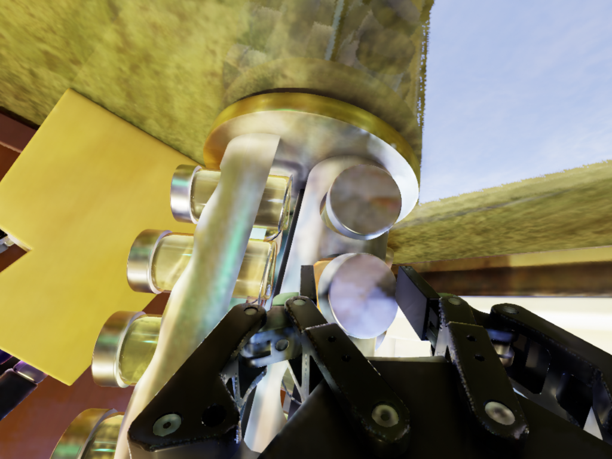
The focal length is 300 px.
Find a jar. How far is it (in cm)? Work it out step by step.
Pixel: (129, 361)
Opposite edges: (122, 342), (154, 353)
Apparent size = √((154 − 122)² + (353 − 342)²) = 34 px
True size ≈ 2.0 cm
Depth = focal length × true size ÷ apparent size = 300 × 2.0 ÷ 34 = 17.6 cm
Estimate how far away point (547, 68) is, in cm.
15.9
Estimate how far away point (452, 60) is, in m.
0.165
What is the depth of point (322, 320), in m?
0.106
